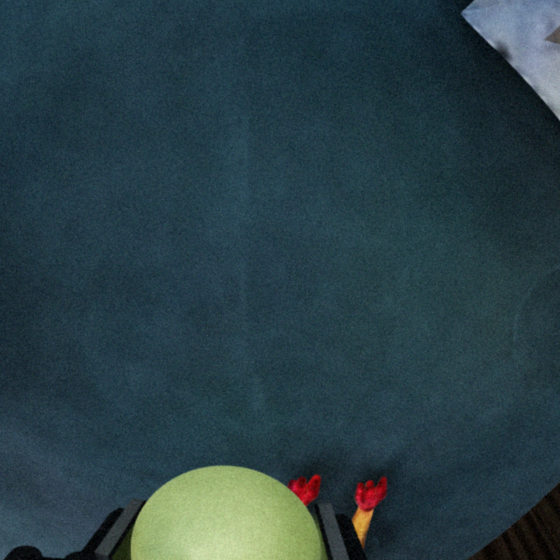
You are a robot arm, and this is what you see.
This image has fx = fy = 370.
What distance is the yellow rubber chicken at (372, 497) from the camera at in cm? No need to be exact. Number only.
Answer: 21
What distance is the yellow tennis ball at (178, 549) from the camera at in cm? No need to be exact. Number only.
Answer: 8
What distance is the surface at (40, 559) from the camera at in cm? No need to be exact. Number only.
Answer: 7
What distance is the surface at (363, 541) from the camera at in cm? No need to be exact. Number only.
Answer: 23
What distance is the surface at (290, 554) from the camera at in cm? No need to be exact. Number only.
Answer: 9
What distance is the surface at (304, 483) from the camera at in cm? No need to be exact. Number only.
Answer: 21
